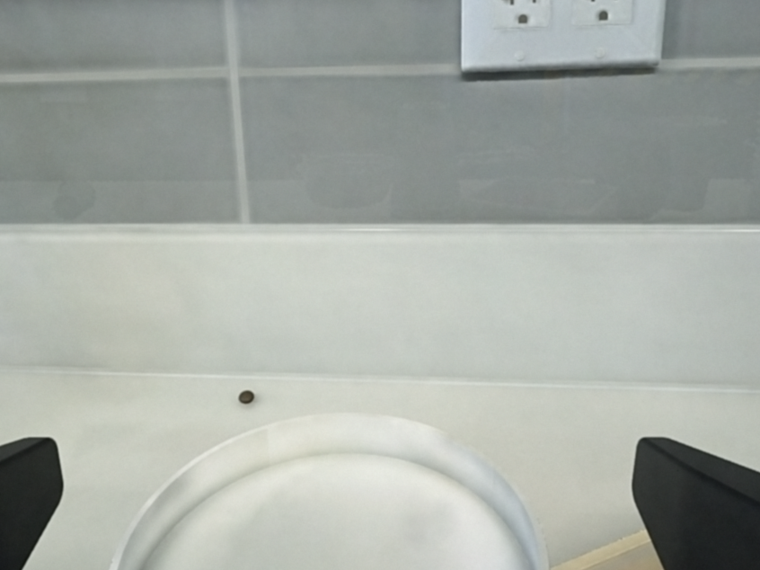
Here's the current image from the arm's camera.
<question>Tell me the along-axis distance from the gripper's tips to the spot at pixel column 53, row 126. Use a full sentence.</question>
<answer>Measured along the approach axis, the fingertips are short of the spot at pixel column 53, row 126 by 32.7 cm.</answer>
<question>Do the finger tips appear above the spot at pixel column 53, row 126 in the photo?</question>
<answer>No.</answer>
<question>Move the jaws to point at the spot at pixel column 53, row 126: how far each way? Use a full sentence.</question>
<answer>The lateral and vertical move bringing the gripper in line with the spot at pixel column 53, row 126 is 21.5 cm to the left and 1.2 cm up.</answer>
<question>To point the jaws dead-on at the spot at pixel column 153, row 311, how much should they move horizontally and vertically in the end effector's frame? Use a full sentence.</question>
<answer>It's 15.6 cm to the left and 11.5 cm down in the gripper's frame.</answer>
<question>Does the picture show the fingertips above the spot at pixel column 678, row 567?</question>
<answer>Yes.</answer>
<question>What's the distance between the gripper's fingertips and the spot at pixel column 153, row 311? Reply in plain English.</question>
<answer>Straight-line range from the fingertips to the spot at pixel column 153, row 311: 36.8 cm.</answer>
